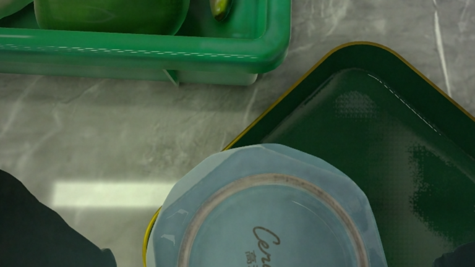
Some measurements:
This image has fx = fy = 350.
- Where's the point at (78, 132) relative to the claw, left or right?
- left
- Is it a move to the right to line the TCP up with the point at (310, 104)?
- yes
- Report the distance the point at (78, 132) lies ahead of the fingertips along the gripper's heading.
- 127mm
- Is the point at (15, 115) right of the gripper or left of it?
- left
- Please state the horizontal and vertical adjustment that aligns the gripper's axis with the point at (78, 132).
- left by 107mm / up by 11mm
